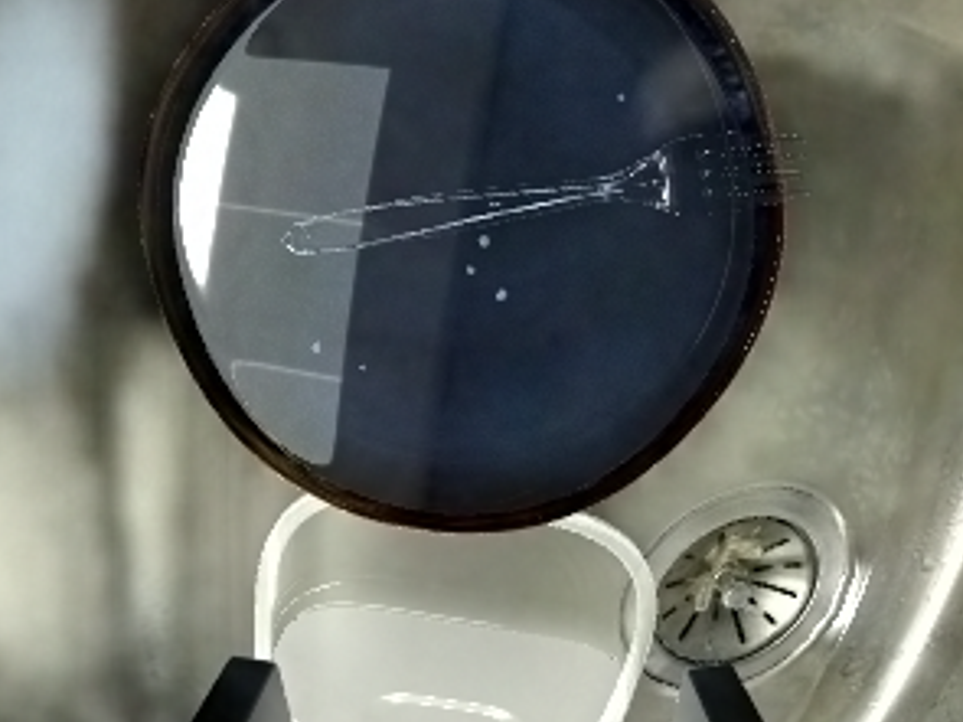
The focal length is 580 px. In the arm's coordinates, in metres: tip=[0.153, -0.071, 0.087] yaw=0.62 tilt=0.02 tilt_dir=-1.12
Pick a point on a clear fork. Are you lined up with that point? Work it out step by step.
Clear fork: at (674, 164)
Where the gripper would land: (487, 453)
Error right in the picture ≈ 0.058 m
Error up in the picture ≈ 0.094 m
Picture right, in the arm's axes = (cos(yaw), sin(yaw)) = (cos(0.62), sin(0.62)) = (0.814, 0.581)
Picture up, in the arm's axes = (-sin(yaw), cos(yaw)) = (-0.581, 0.814)
Move = error right · picture right + error up · picture up = 0.058 · (0.814, 0.581) + 0.094 · (-0.581, 0.814) = (-0.007, 0.110) m
Target = tip + move = (0.153, -0.071) + (-0.007, 0.110) = (0.146, 0.039) m
Distance to move = √((-0.007)² + 0.110²) = 0.110 m
Lined up (within 0.02 m)? 0.110 ≥ 0.02, so no
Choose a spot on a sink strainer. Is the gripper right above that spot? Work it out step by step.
Sink strainer: at (752, 573)
Where the gripper would land: (487, 453)
Error right in the picture ≈ 0.131 m
Error up in the picture ≈ -0.091 m
Picture right, in the arm's axes = (cos(yaw), sin(yaw)) = (cos(0.62), sin(0.62)) = (0.814, 0.581)
Picture up, in the arm's axes = (-sin(yaw), cos(yaw)) = (-0.581, 0.814)
Move = error right · picture right + error up · picture up = 0.131 · (0.814, 0.581) + (-0.091) · (-0.581, 0.814) = (0.160, 0.002) m
Target = tip + move = (0.153, -0.071) + (0.160, 0.002) = (0.313, -0.069) m
Distance to move = √(0.160² + 0.002²) = 0.160 m
Lined up (within 0.02 m)? 0.160 ≥ 0.02, so no
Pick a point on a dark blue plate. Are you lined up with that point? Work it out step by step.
Dark blue plate: at (608, 347)
Where the gripper would land: (487, 453)
Error right in the picture ≈ 0.040 m
Error up in the picture ≈ 0.035 m
Picture right, in the arm's axes = (cos(yaw), sin(yaw)) = (cos(0.62), sin(0.62)) = (0.814, 0.581)
Picture up, in the arm's axes = (-sin(yaw), cos(yaw)) = (-0.581, 0.814)
Move = error right · picture right + error up · picture up = 0.040 · (0.814, 0.581) + 0.035 · (-0.581, 0.814) = (0.012, 0.052) m
Target = tip + move = (0.153, -0.071) + (0.012, 0.052) = (0.165, -0.019) m
Distance to move = √(0.012² + 0.052²) = 0.053 m
Lined up (within 0.02 m)? 0.053 ≥ 0.02, so no
